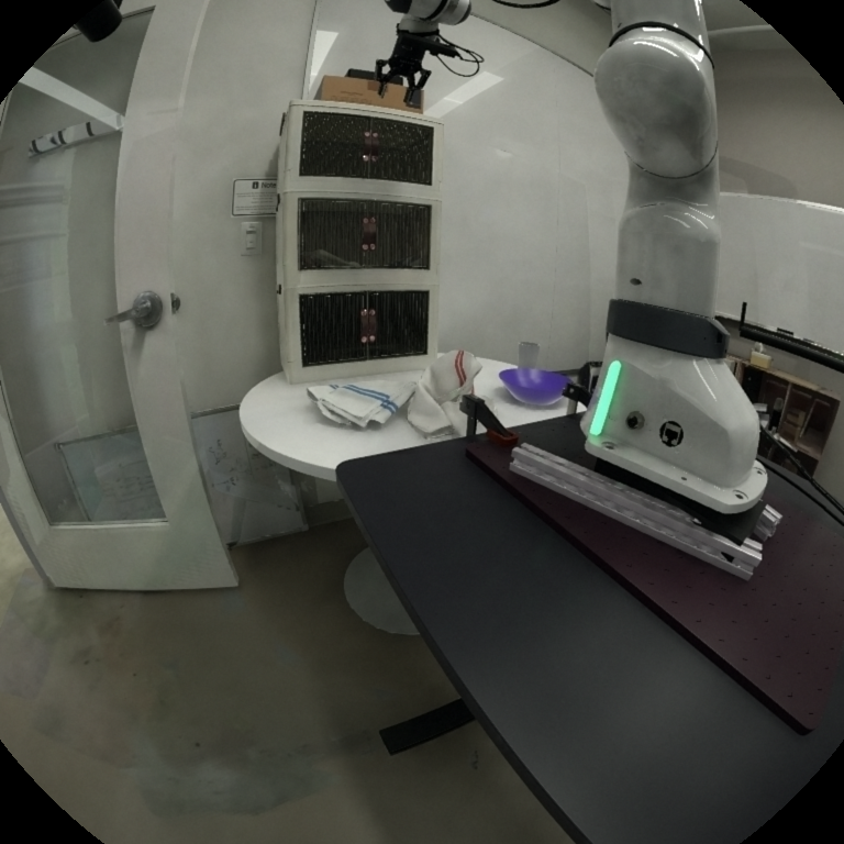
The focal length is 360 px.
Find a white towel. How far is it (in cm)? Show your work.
Location: (380, 392)
Edges: (319, 407), (409, 400)
Size in the image = sqrt((409 - 319)**2 + (407 - 400)**2) = 90 px
Actual size ~ 19.8 cm
Distance = focal length * actual size / size in the image = 360 * 19.8 / 90 = 79.2 cm
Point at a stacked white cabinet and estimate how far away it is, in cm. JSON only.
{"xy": [357, 173], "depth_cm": 82.6}
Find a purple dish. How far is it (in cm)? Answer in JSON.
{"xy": [543, 381], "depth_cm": 96.7}
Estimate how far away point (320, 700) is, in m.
0.784
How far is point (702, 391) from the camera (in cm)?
23.8
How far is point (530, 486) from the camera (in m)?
0.354
